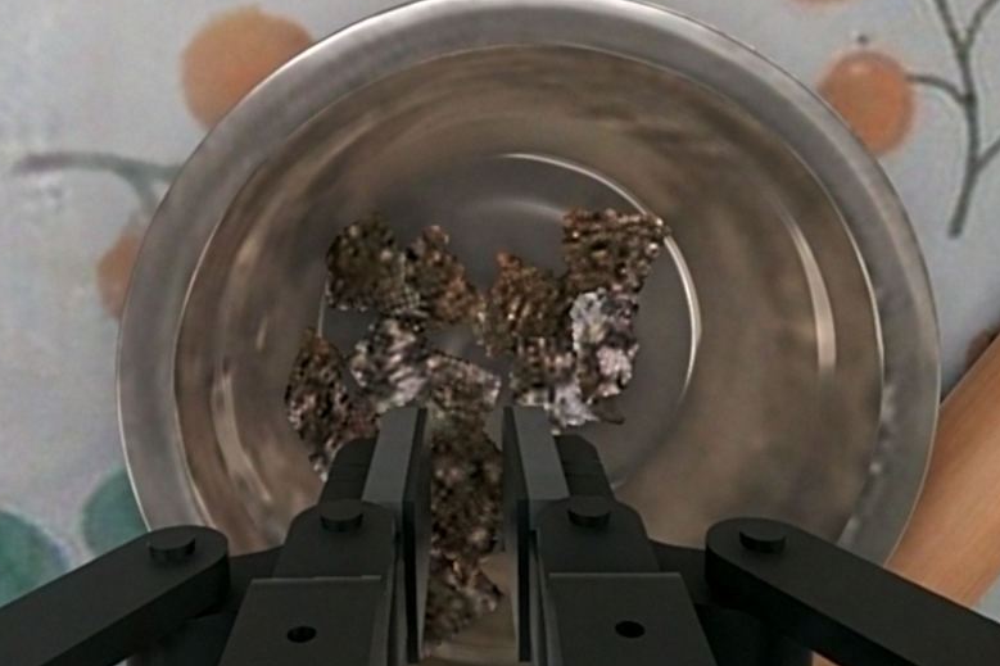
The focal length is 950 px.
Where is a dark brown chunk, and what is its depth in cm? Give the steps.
Location: (360, 281)
Endpoints: (370, 211), (373, 309)
Size in pixels = sqrt((373 - 370)^2 + (309 - 211)^2) = 98 px
Physical size: about 1.9 cm
Distance from the camera = focal length * physical size / size in pixels = 950 * 1.9 / 98 = 18.4 cm
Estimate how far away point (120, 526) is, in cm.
20.7
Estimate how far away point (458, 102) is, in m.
0.164
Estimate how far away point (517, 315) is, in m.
0.196
